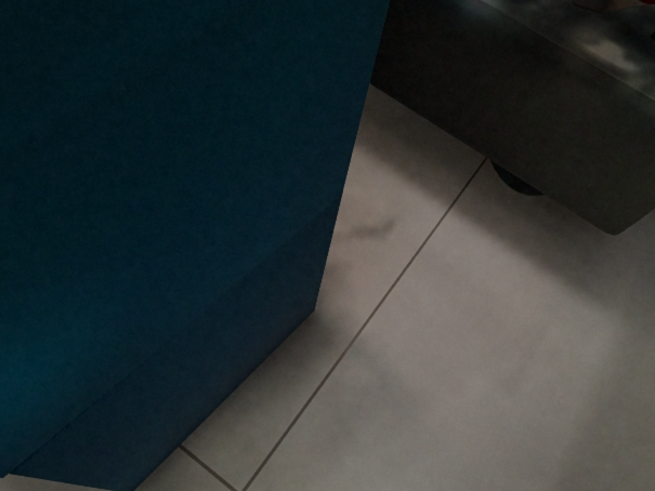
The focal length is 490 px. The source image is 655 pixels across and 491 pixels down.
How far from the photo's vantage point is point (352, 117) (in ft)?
0.542

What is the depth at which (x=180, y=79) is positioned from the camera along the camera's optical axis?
94 mm

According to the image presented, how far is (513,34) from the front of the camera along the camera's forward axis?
0.873ft

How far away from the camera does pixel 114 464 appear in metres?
0.215

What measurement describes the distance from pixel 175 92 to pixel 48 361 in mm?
76

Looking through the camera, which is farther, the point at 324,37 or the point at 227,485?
the point at 227,485

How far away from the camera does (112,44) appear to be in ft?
0.255

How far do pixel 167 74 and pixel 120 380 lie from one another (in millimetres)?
112

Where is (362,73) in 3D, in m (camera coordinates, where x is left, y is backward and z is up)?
(-0.011, -0.149, 0.053)

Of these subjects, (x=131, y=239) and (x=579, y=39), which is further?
(x=579, y=39)

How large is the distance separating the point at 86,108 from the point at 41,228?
0.083 feet

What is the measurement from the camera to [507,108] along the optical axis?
302 millimetres

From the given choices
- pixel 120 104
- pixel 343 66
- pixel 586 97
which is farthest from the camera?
pixel 586 97

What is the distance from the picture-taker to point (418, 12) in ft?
0.965

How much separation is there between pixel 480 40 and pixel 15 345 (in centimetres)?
27.3

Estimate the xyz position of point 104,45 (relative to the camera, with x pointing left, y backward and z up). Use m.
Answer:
(0.034, -0.077, 0.031)

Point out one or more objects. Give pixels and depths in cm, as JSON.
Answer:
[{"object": "blue block", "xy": [226, 334], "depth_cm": 21.9}]

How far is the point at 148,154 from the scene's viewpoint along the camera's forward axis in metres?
0.101
